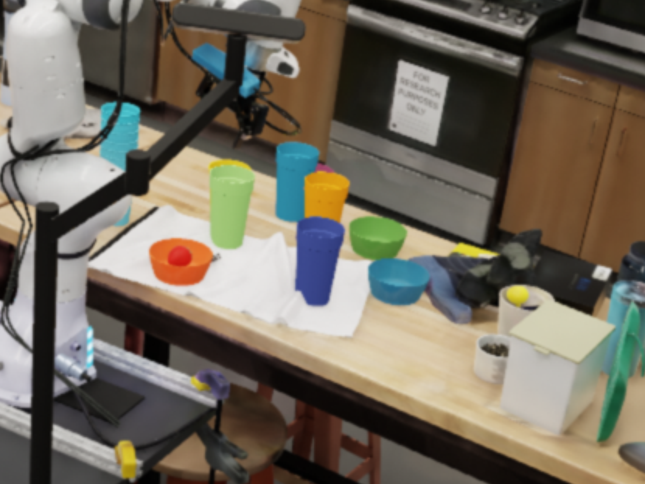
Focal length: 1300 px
Let me know the depth of the light green cup at column 224, row 187. Use m. Answer: 2.53 meters
How far is the white container at column 550, row 385 located from the blue bowl at column 386, row 277? Use m. Answer: 0.53 meters
Does the blue bowl at column 386, row 277 lie farther from the camera than the white container at column 550, row 385? Return a boolean. Answer: true
Is the separation between the black gloves at column 501, row 276 and the camera under 6 meters? Return a boolean. Answer: true
Need depth of the spot at column 482, row 315 from the camera. Use m. Answer: 2.48 meters
Camera-to-spot at column 627, row 458 range? Use m. Answer: 2.06 meters
